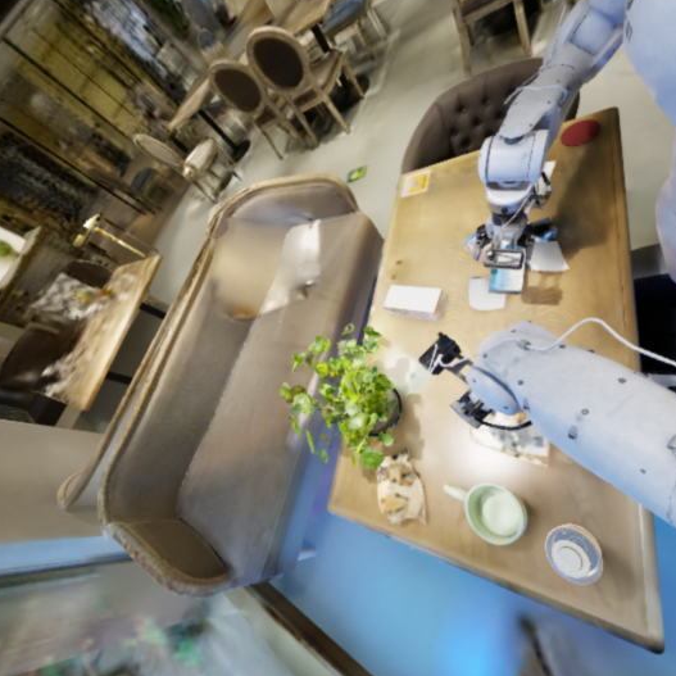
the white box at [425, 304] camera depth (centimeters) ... 88.6
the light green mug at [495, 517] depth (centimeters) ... 65.8
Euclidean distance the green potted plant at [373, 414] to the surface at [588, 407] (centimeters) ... 43.5
